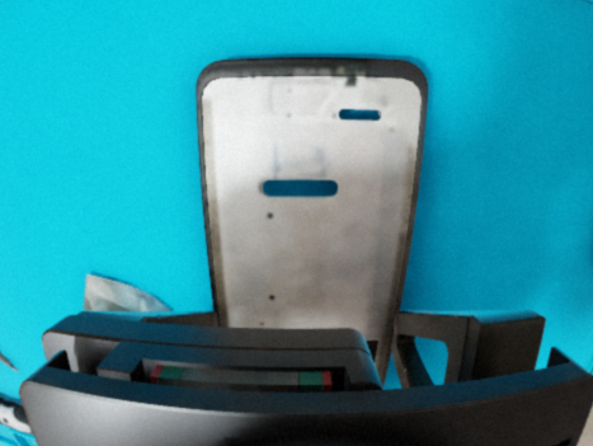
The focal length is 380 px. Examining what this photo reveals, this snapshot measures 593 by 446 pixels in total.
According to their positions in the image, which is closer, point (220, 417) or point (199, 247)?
point (220, 417)

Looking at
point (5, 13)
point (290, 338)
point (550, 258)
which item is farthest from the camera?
point (550, 258)

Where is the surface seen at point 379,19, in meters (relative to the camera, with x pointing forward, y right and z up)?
(0.109, 0.026, 0.065)

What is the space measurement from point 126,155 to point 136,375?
3.70 inches

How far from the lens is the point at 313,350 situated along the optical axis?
65 millimetres

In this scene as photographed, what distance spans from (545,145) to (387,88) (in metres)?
0.070

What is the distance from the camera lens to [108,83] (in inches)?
4.63

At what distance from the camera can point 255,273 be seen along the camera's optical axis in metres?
0.137

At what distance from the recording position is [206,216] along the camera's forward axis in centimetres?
12.9

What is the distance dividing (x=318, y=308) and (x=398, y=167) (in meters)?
0.060

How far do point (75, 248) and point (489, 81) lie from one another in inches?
6.84

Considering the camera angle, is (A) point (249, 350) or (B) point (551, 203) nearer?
(A) point (249, 350)

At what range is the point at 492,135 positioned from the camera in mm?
123

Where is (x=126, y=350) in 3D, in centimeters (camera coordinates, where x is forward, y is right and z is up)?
(6.2, -3.0, -2.3)

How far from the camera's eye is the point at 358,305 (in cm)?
14.0

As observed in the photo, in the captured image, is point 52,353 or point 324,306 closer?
point 52,353

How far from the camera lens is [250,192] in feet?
0.411

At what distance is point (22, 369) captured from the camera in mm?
180

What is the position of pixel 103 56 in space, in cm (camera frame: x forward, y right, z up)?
(11.4, -6.8, 5.8)

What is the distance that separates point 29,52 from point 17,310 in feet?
0.424

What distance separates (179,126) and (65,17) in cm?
6.2

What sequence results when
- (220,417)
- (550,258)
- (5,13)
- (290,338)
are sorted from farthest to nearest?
(550,258), (5,13), (290,338), (220,417)

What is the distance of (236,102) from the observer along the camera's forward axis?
114 mm
